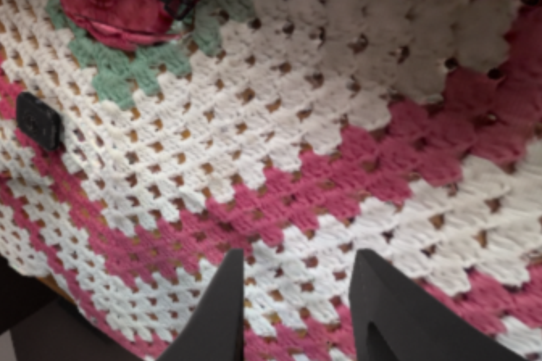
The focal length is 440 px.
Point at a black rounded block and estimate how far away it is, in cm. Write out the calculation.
Pixel: (36, 120)
Opposite edges: (16, 103), (59, 137)
Apparent size = sqrt((59 - 16)**2 + (137 - 103)**2) = 55 px
True size ~ 4.4 cm
Depth = focal length * true size / apparent size = 440 * 4.4 / 55 = 35.2 cm
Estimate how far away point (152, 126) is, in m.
0.302
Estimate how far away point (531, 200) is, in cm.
19.5
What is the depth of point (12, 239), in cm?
47.4
